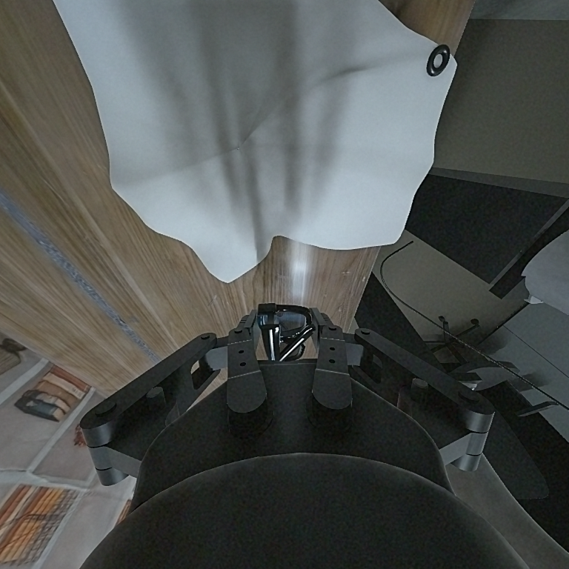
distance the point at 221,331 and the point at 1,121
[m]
0.359

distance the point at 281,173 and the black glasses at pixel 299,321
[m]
0.138

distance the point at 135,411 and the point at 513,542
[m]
0.670

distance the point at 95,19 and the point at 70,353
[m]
0.606

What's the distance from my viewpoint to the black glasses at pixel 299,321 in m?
0.145

